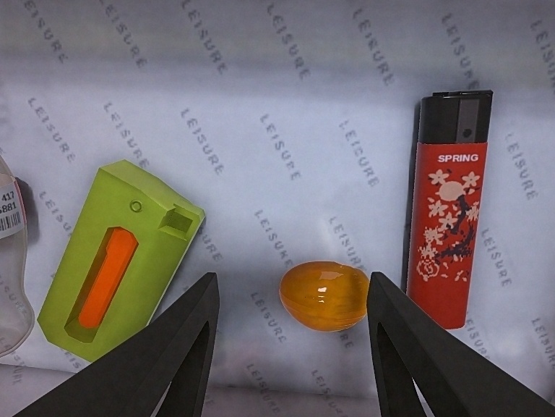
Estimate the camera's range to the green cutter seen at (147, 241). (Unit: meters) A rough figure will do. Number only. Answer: 0.12
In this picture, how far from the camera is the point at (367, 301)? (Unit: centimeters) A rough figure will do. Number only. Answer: 11
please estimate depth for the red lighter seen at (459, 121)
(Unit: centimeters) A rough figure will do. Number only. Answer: 11
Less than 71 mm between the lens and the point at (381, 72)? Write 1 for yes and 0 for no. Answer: 0
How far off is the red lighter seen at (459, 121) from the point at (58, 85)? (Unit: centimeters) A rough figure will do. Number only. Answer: 13
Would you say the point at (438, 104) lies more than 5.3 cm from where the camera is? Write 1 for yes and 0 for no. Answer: 1
